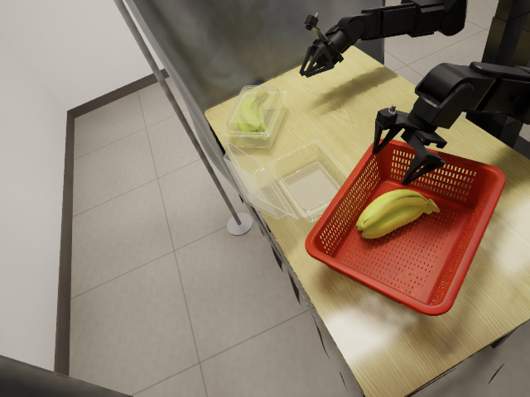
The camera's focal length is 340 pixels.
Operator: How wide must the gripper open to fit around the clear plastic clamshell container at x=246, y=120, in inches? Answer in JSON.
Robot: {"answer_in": 6.0}
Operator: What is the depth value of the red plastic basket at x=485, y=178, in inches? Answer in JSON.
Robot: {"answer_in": 26.9}
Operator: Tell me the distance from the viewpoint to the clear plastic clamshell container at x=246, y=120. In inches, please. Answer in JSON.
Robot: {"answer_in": 38.4}
